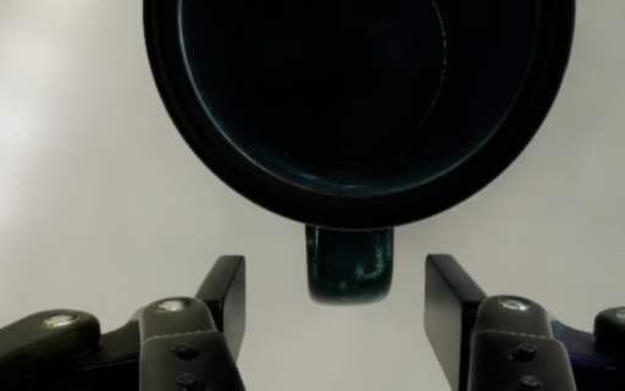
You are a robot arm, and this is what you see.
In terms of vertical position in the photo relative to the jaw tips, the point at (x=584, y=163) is further up.
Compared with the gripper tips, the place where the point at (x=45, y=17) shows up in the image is higher.
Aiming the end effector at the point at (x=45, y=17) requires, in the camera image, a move up.
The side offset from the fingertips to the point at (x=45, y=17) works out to 0.116 metres left.
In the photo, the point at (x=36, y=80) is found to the left of the gripper.
